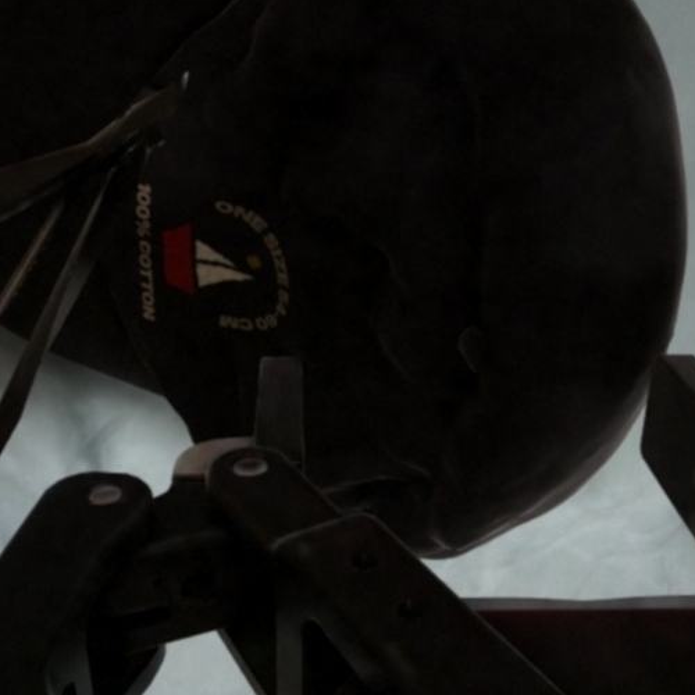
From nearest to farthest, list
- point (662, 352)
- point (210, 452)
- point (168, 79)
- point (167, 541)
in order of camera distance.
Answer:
1. point (167, 541)
2. point (210, 452)
3. point (662, 352)
4. point (168, 79)

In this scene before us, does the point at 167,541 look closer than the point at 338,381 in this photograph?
Yes

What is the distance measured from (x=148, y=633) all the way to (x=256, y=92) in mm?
170

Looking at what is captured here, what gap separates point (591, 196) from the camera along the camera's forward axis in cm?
21.0

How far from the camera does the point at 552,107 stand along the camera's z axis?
0.212m

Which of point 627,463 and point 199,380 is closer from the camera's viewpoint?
point 199,380

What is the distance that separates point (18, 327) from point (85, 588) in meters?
0.272

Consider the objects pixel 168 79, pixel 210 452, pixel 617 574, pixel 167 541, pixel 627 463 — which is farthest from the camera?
pixel 617 574

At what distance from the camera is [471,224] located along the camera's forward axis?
0.238m

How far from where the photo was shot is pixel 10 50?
289mm

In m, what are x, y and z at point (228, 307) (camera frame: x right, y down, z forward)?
(-0.039, -0.013, 0.294)

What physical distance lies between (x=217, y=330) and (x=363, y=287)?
0.060 metres

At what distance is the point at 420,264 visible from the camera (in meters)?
0.238

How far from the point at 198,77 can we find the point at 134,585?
18.7cm

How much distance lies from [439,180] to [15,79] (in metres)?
0.147

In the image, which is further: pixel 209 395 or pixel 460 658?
pixel 209 395

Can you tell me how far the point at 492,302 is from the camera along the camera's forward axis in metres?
0.230

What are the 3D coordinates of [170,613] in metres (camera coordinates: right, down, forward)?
(-0.023, 0.035, 0.117)

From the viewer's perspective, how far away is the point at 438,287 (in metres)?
0.240

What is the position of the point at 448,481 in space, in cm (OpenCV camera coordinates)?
(2.9, 3.8, 25.7)

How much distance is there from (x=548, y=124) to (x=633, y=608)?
0.140 meters

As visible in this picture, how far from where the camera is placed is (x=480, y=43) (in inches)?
8.69

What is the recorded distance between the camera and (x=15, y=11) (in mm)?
292
